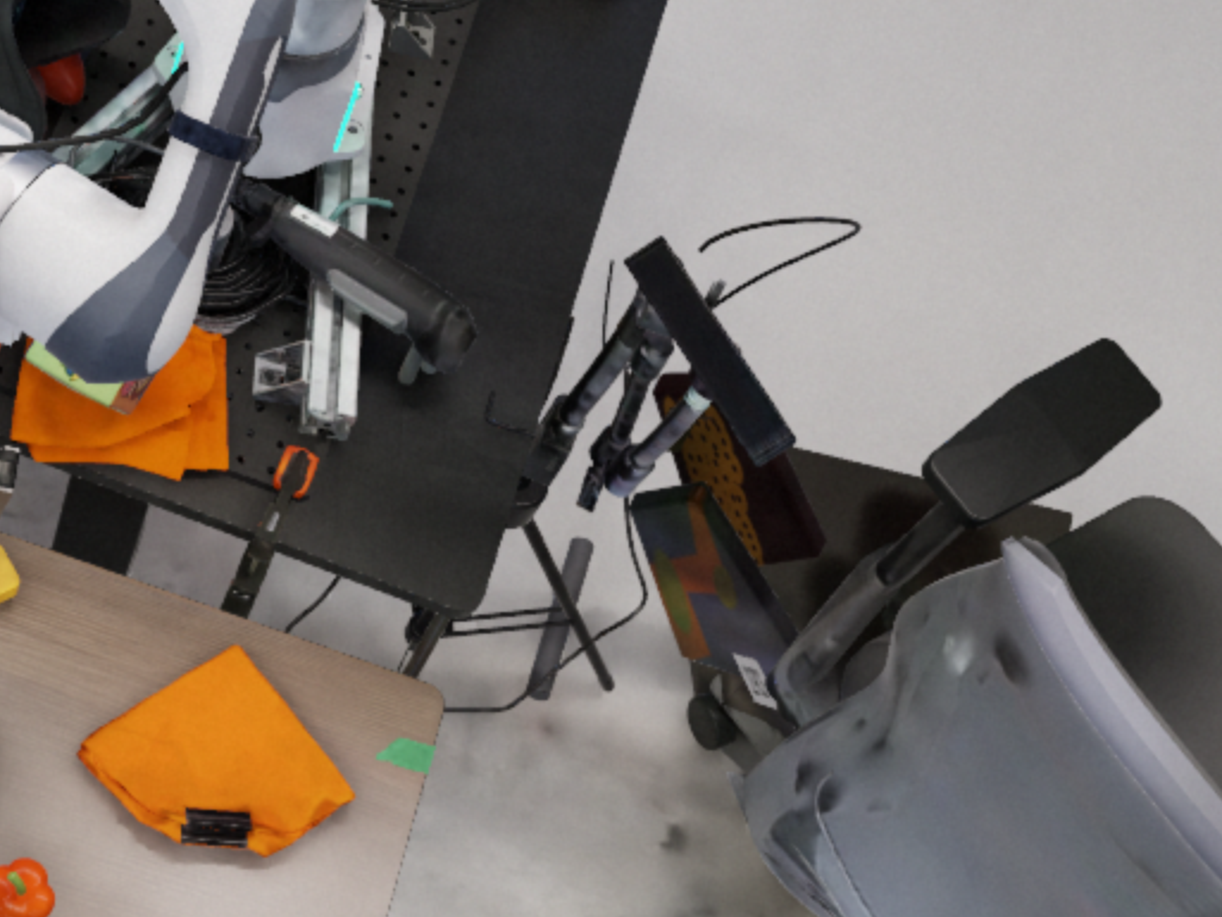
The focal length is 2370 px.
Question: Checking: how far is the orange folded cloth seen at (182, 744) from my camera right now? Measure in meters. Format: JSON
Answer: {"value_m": 1.75}

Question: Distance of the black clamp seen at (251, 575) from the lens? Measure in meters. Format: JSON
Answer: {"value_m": 1.88}

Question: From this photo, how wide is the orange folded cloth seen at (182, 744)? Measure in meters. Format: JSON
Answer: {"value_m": 0.14}

